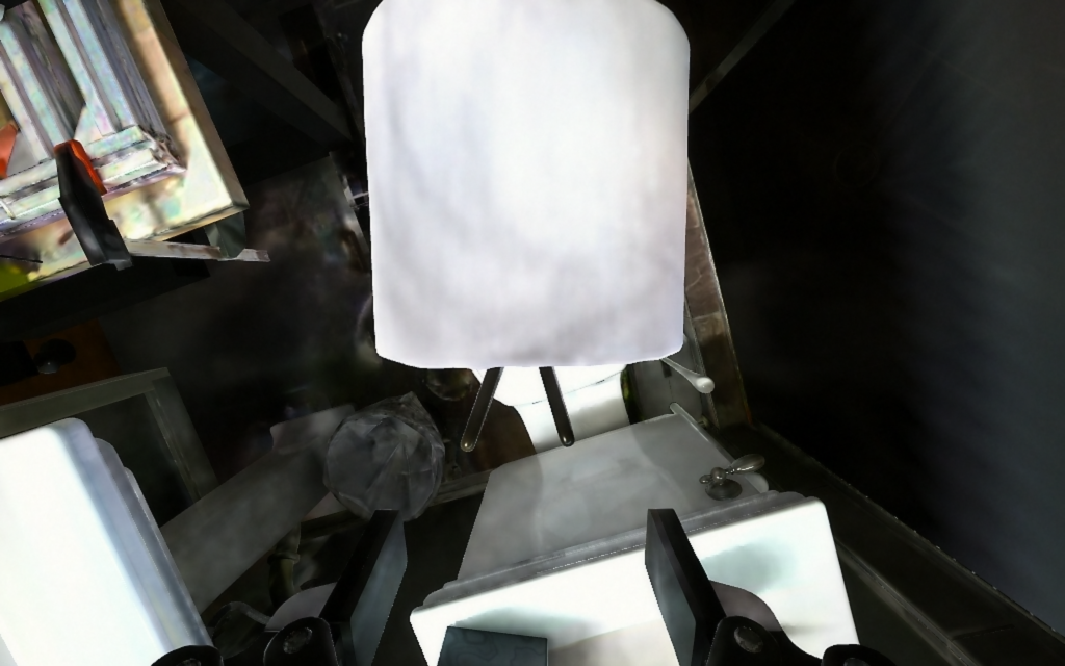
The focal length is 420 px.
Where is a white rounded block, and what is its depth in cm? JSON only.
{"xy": [590, 208], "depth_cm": 12.3}
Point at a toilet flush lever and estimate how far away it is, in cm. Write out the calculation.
Pixel: (746, 465)
Endpoints: (699, 480), (764, 458)
Size in pixels = √((764 − 699)² + (480 − 458)²) = 69 px
Actual size ≈ 8.4 cm
Distance from the camera = focal length × actual size ÷ size in pixels = 420 × 8.4 ÷ 69 = 51.1 cm
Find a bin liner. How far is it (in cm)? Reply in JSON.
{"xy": [413, 454], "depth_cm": 111.7}
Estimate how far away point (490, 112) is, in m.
0.117
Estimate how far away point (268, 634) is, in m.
0.091
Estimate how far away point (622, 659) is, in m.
0.470
